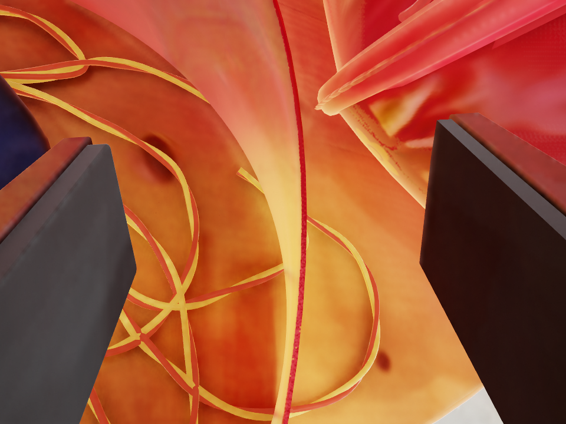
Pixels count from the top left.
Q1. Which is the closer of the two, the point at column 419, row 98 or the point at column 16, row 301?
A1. The point at column 16, row 301

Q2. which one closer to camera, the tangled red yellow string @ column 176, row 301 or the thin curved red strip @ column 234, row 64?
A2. The thin curved red strip

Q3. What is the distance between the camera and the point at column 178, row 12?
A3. 18.1 cm

